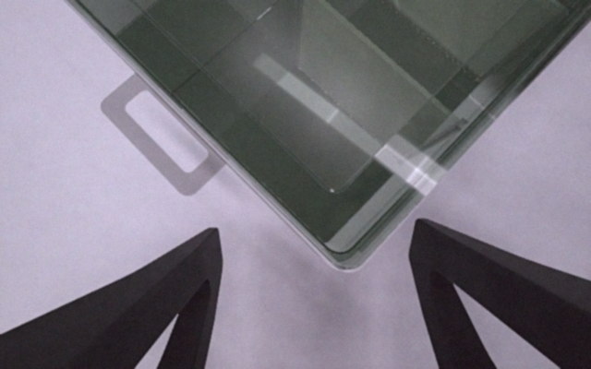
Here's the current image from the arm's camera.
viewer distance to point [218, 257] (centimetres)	9.2
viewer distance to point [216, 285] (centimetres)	8.9
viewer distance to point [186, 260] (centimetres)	6.6
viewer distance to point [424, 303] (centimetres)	8.5
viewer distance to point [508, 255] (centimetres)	5.9
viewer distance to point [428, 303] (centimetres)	8.2
